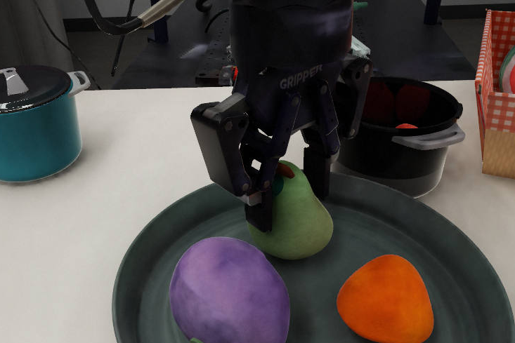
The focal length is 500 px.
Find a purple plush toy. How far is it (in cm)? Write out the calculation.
Pixel: (216, 315)
Endpoints: (186, 338), (276, 270)
Span in pixels = sqrt((276 - 186)^2 + (338 - 270)^2) = 113 px
Real span ≈ 6.4 cm
Depth = focal length * real span / span in pixels = 500 * 6.4 / 113 = 28.3 cm
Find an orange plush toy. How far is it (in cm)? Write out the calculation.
Pixel: (383, 315)
Endpoints: (347, 325), (425, 287)
Span in pixels = sqrt((425 - 347)^2 + (325 - 287)^2) = 87 px
Real span ≈ 5.3 cm
Depth = focal length * real span / span in pixels = 500 * 5.3 / 87 = 30.5 cm
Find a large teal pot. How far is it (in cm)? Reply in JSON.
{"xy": [5, 144], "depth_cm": 47.0}
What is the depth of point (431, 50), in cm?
91.9
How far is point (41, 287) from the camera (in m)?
0.377
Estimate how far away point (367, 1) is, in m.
1.233
